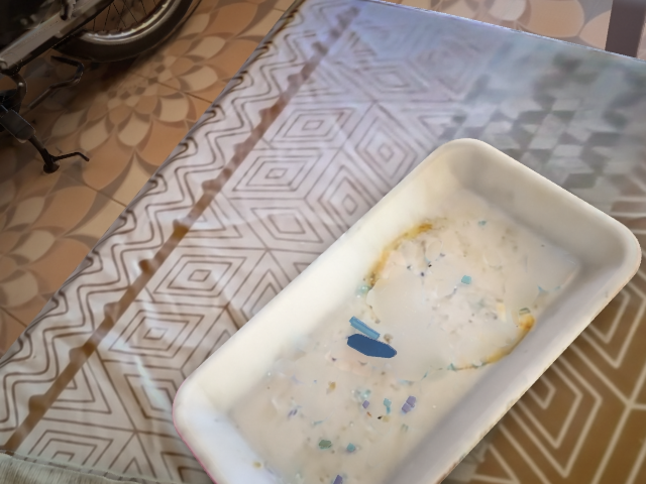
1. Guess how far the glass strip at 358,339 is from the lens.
39.1 centimeters
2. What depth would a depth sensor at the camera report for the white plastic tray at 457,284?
40.1 centimeters
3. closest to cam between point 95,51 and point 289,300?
point 289,300
